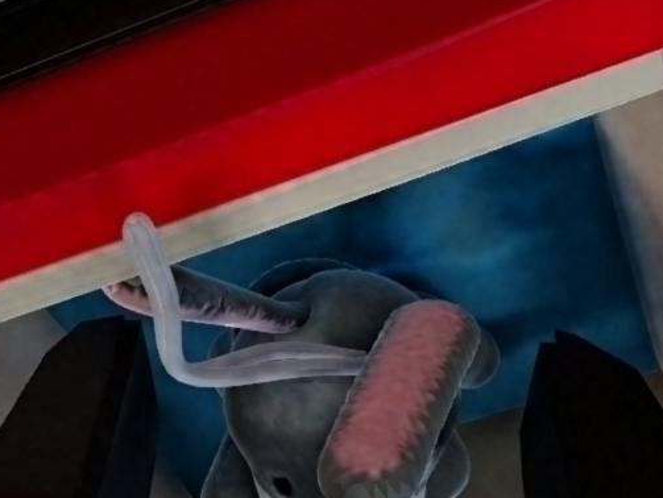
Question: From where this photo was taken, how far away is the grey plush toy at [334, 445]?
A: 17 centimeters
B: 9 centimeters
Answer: B

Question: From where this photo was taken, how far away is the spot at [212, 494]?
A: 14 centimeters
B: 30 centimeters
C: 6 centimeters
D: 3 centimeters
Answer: A

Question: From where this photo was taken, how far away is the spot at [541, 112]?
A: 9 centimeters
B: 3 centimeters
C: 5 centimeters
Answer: A

